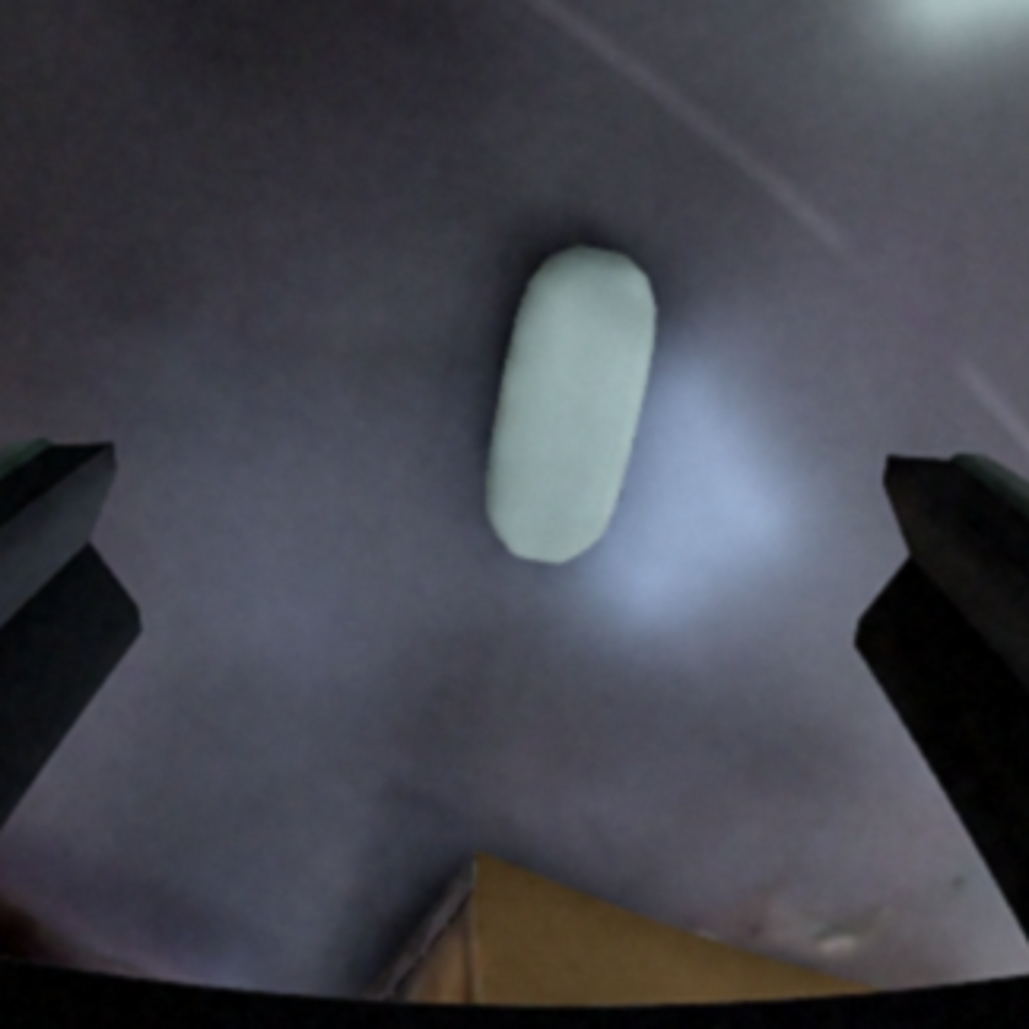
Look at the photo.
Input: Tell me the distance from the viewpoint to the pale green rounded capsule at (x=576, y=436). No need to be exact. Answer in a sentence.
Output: That's 0.16 m.
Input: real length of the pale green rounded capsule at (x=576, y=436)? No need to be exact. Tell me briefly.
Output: Roughly 0.06 m.
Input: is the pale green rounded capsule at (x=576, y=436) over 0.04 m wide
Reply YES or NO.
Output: NO
